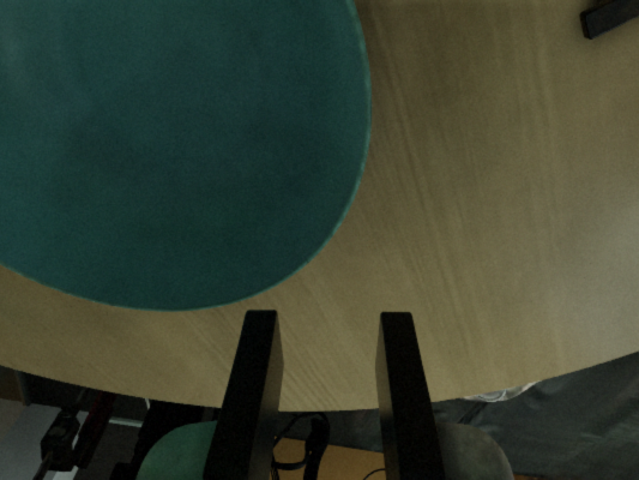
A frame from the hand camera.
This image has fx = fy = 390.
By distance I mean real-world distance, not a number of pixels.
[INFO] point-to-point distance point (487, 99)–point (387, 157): 0.055 m
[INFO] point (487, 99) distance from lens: 0.183 m
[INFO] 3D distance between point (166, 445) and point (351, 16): 0.110 m
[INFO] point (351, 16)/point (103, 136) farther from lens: point (103, 136)
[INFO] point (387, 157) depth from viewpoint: 0.202 m
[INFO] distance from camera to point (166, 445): 0.067 m
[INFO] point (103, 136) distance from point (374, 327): 0.204 m
